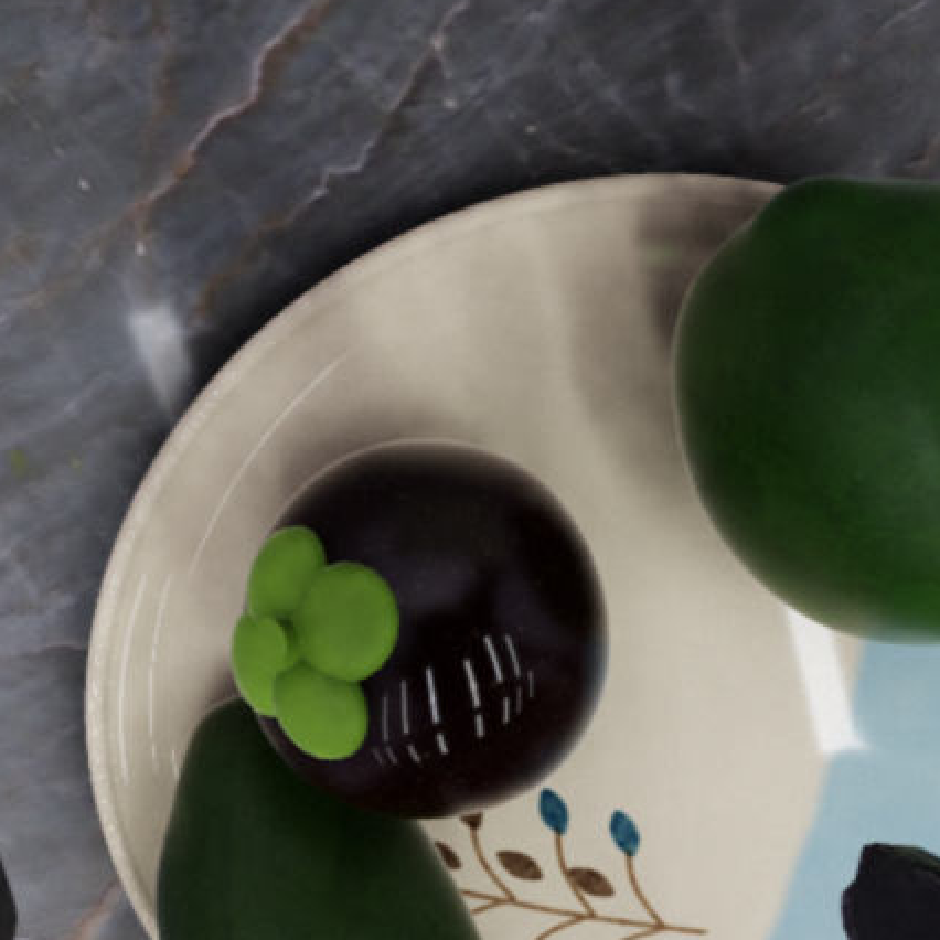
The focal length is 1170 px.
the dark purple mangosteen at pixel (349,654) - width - 6 cm.
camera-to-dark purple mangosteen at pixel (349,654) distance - 17 cm.
